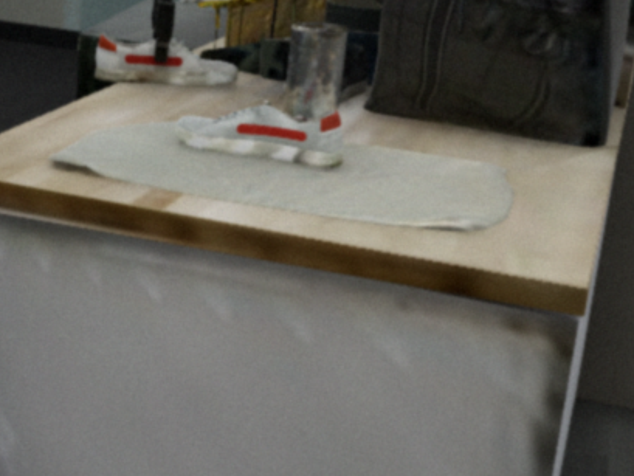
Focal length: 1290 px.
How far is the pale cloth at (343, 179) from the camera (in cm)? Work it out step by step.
Physical span ≈ 59.0 cm
Opposite edges: (74, 143), (512, 203)
Apparent span = √((512 - 74)² + (203 - 143)²) = 442 px
Distance = focal length × physical span / apparent span = 1290 × 59.0 / 442 = 172.2 cm
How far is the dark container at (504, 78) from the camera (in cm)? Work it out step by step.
Physical span ≈ 40.1 cm
Opposite edges: (382, 5), (624, 49)
Apparent span = √((624 - 382)² + (49 - 5)²) = 246 px
Distance = focal length × physical span / apparent span = 1290 × 40.1 / 246 = 210.3 cm
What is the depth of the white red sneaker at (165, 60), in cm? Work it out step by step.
Physical span ≈ 23.4 cm
Opposite edges: (96, 56), (232, 64)
Apparent span = √((232 - 96)² + (64 - 56)²) = 136 px
Distance = focal length × physical span / apparent span = 1290 × 23.4 / 136 = 222.0 cm
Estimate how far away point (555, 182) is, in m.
1.78
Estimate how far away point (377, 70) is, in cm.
208.4
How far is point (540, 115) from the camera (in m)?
1.99
